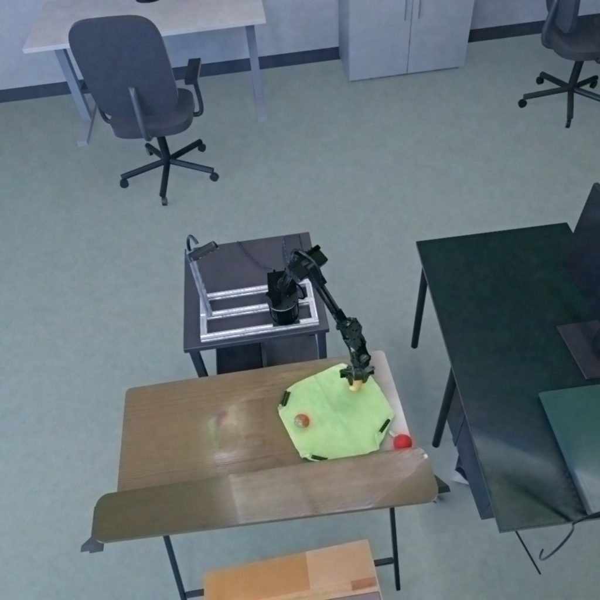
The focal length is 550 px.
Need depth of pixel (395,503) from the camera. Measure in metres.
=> 1.26m
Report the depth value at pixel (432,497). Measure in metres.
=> 1.27m
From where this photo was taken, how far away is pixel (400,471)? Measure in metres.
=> 1.31m
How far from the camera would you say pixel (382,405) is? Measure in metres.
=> 1.57m
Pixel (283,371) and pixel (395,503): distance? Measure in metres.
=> 0.56m
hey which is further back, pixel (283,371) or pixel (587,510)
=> pixel (283,371)
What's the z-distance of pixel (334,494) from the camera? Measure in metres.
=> 1.29m
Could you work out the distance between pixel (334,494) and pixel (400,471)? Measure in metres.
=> 0.17m
